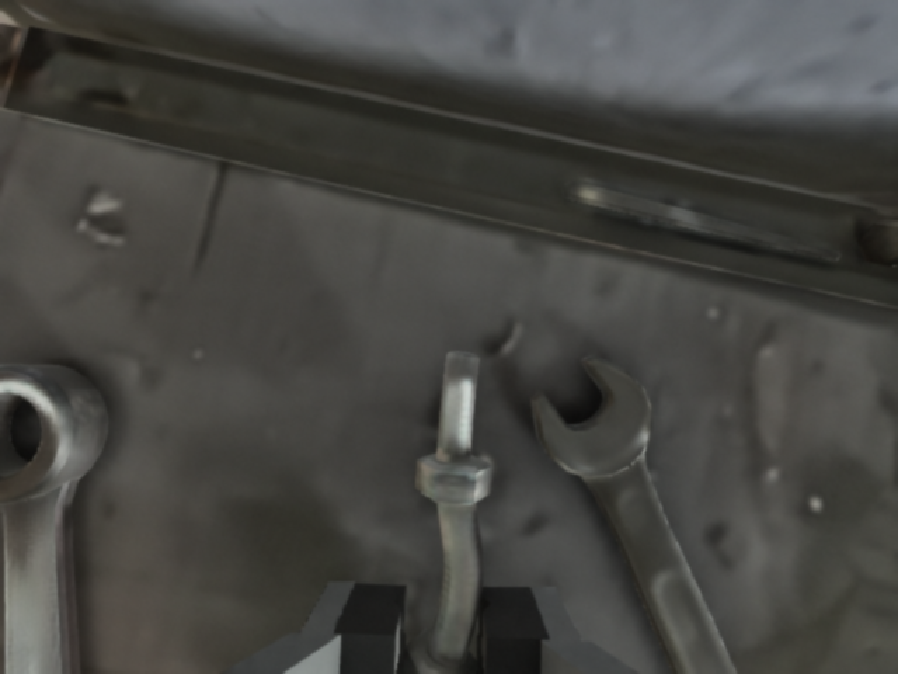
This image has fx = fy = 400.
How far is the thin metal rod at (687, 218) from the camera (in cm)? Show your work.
Real span ≈ 8.7 cm
Endpoints: (564, 188), (840, 257)
Span in the image = √((840 − 564)² + (257 − 188)²) = 284 px
Distance = focal length × real span / span in the image = 400 × 8.7 / 284 = 12.3 cm
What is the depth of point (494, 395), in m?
0.101
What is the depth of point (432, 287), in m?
0.103
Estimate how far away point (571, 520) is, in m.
0.098
